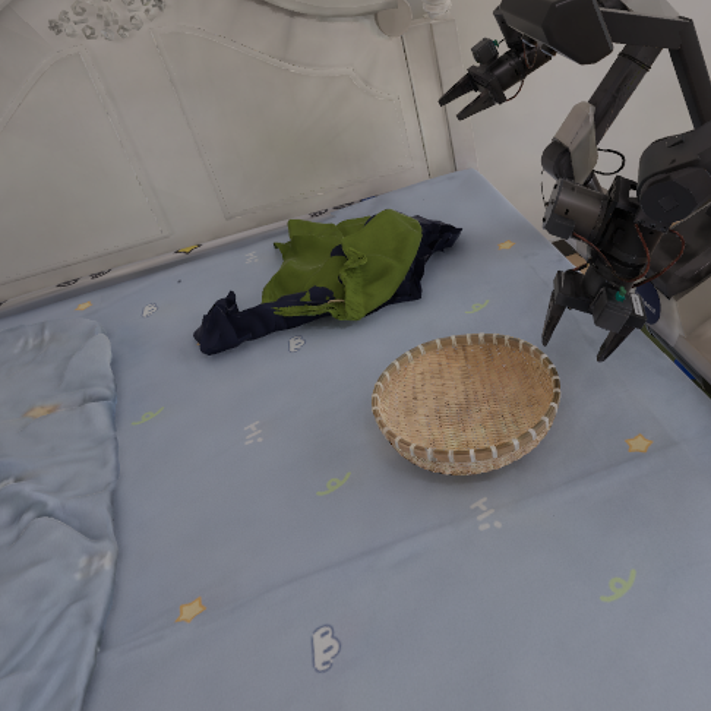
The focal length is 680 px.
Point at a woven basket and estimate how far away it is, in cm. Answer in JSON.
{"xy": [424, 451], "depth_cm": 89.7}
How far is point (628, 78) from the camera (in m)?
1.282
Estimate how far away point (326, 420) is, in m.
1.100
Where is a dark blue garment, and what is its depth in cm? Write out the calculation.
Location: (236, 331)
Opposite edges: (193, 332), (326, 288)
Size in the image = sqrt((326 - 193)^2 + (332 - 288)^2) = 140 px
True size ≈ 28.2 cm
Depth = focal length * true size / size in the image = 680 * 28.2 / 140 = 137.0 cm
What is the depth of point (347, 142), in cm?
170.5
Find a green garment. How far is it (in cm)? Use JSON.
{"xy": [372, 246], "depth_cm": 136.0}
